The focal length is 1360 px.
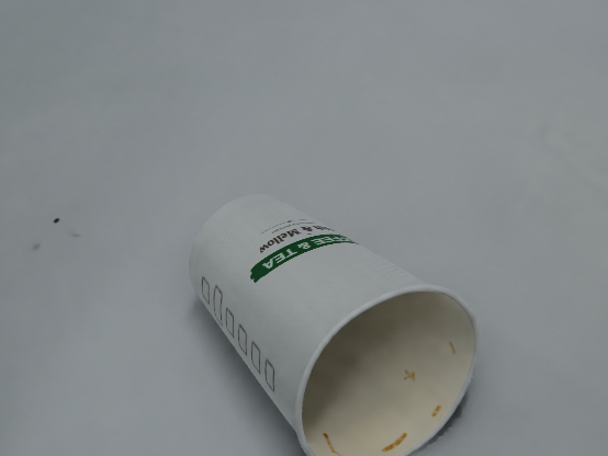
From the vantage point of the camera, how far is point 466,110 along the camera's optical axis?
73.3 centimetres

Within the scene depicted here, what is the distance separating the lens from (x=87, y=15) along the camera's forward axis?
0.824m

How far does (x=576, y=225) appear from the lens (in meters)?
0.659

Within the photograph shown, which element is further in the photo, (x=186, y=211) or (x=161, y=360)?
(x=186, y=211)

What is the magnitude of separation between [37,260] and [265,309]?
16.8 cm

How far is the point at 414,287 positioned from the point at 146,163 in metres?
0.241

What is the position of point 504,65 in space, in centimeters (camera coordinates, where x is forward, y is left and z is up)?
(76.1, -11.2, 9.1)

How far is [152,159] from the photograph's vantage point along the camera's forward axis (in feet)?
2.352

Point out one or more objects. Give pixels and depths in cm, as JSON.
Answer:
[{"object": "white paper cup", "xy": [271, 291], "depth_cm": 54.3}]

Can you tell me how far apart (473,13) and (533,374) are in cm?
28.5

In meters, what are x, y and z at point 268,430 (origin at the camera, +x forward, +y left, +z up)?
(0.575, 0.015, -0.086)

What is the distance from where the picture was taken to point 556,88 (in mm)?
743

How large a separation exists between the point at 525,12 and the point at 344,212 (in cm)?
20.3

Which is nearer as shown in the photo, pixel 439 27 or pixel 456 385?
pixel 456 385

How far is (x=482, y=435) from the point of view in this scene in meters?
0.566

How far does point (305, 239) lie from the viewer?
56.0 cm

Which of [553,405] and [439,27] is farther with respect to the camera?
[439,27]

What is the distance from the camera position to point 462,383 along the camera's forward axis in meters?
0.559
